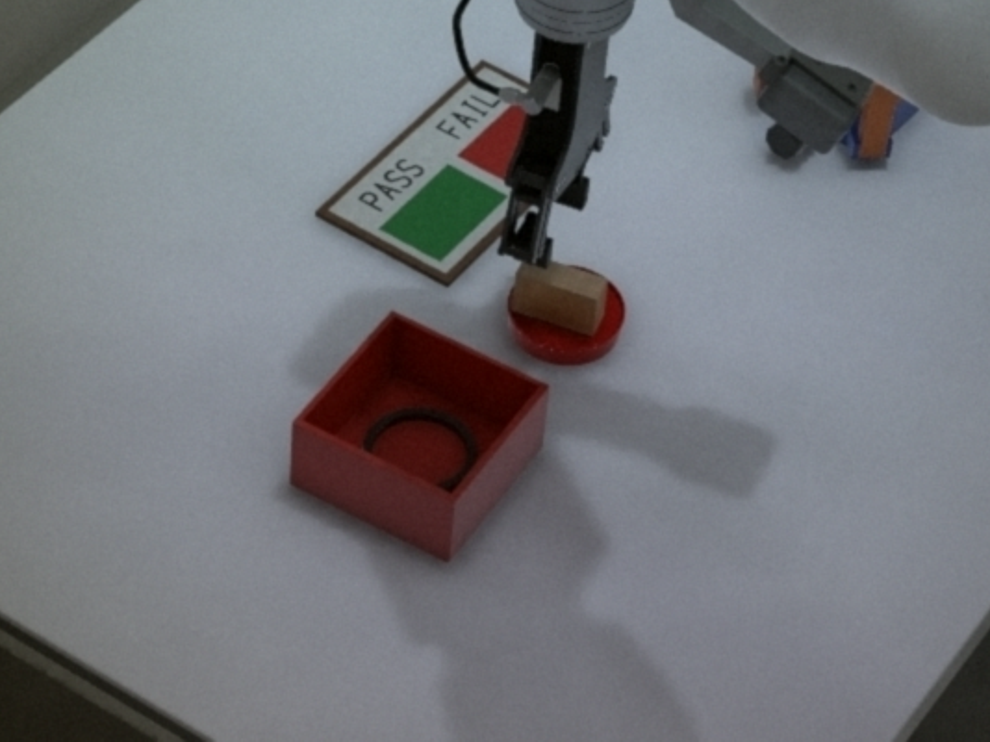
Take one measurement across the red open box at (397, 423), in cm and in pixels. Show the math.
Physical size ≈ 10.6 cm
Endpoints: (322, 386), (514, 482)
Apparent size = √((514 - 322)² + (482 - 386)²) = 215 px
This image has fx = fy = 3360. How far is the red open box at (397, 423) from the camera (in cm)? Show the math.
Depth = focal length × physical size / apparent size = 3360 × 10.6 / 215 = 165.7 cm
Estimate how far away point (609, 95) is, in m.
1.668
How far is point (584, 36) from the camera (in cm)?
156.8
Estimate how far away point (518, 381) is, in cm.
165.7
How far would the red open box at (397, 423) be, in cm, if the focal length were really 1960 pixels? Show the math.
Depth = focal length × physical size / apparent size = 1960 × 10.6 / 215 = 96.6 cm
